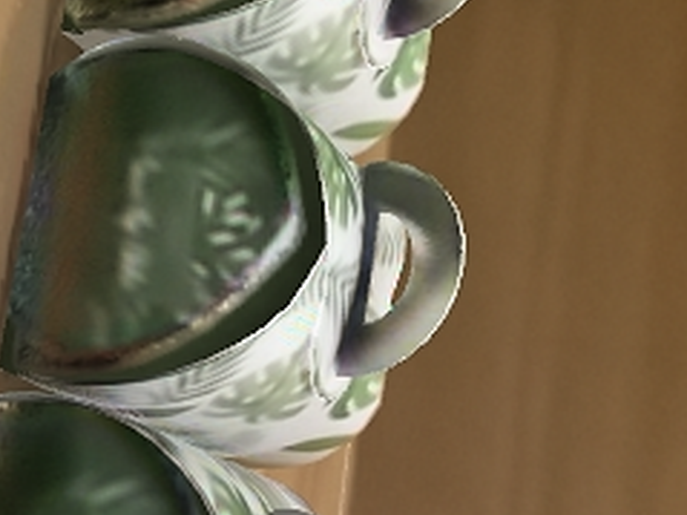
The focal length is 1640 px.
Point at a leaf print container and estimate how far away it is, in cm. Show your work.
Pixel: (283, 352)
Opposite edges: (32, 179), (430, 335)
Size in the image = √((430 − 32)² + (335 − 179)²) = 427 px
Physical size ≈ 8.2 cm
Distance from the camera = focal length × physical size ÷ size in the image = 1640 × 8.2 ÷ 427 = 31.5 cm
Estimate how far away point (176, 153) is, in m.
0.307
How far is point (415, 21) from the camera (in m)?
0.323
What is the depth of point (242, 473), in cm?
30.8
